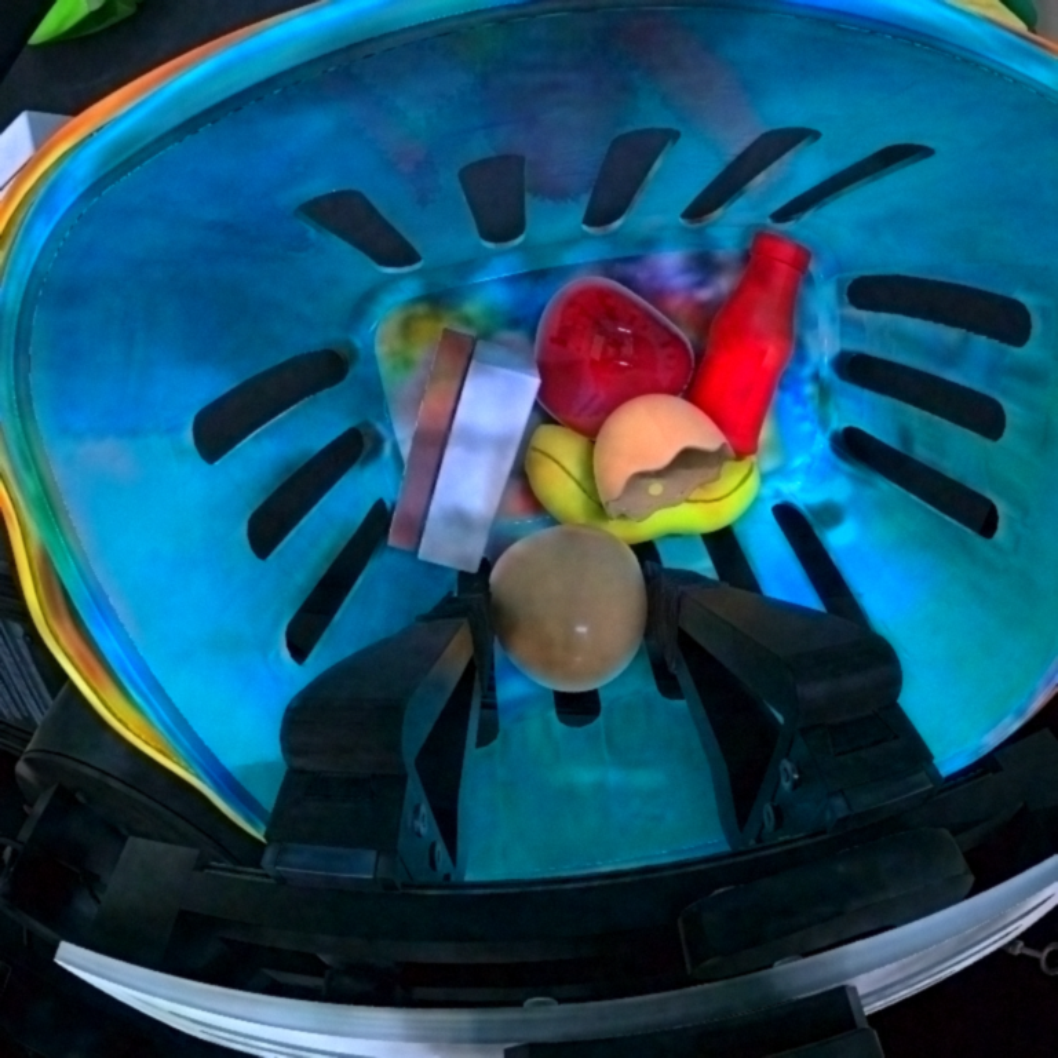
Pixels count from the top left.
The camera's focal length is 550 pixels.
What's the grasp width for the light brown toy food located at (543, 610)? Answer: Best guess: 0.039 metres.
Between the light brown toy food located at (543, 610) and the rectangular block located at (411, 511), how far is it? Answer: Somewhere around 0.074 metres.
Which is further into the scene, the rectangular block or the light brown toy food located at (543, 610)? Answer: The rectangular block, it's more distant.
